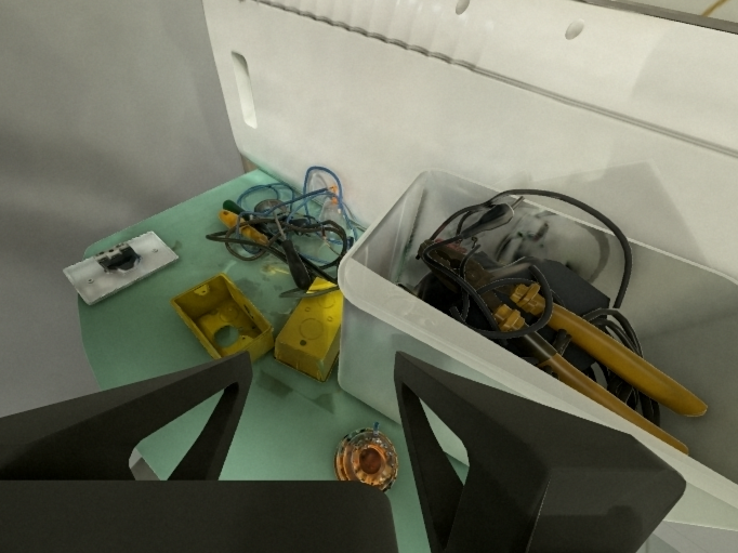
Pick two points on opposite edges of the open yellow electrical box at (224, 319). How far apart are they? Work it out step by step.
Real size ≈ 11.2 cm
Opposite edges: (197, 284), (256, 360)
Size in the image = sqrt((256 - 197)^2 + (360 - 284)^2) = 96 px
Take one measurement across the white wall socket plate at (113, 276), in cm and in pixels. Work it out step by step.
Real size ≈ 5.2 cm
Opposite edges: (112, 247), (131, 284)
Size in the image = sqrt((131 - 112)^2 + (284 - 247)^2) = 42 px
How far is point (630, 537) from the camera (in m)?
0.038
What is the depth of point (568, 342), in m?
0.189
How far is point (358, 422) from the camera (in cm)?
26.7
